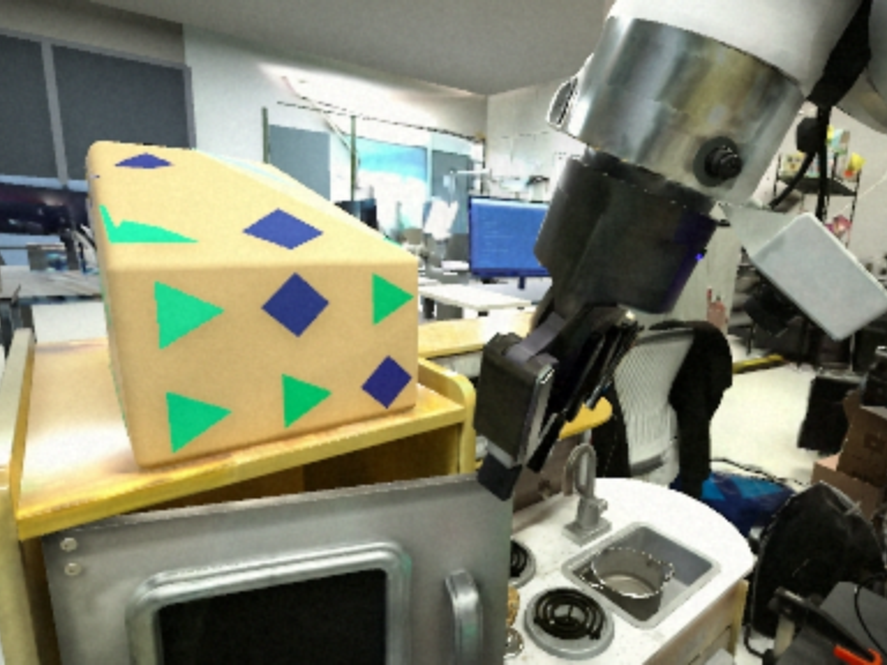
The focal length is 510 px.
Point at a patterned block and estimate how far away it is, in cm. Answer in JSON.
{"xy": [199, 310], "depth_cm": 28.2}
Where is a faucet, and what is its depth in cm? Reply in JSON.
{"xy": [590, 465], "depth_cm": 96.4}
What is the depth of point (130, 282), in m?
0.261
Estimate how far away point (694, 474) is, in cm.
160.6
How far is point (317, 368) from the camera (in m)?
0.333
